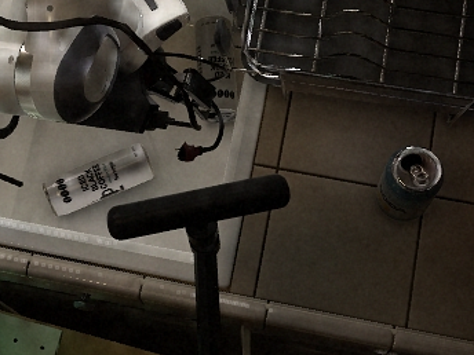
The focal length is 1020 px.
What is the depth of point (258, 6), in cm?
132.8
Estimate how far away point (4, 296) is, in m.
1.675
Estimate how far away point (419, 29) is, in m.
1.318
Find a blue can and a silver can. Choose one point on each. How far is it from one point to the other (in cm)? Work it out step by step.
Blue can: pixel (409, 168), depth ≈ 115.6 cm
Silver can: pixel (91, 176), depth ≈ 145.5 cm
Offset in the image plane ≈ 38.0 cm
Depth offset = 145.5 − 115.6 = 29.9 cm
Distance = √(offset in the image plane² + depth offset²) = √(38.0² + 29.9²) = 48.4 cm
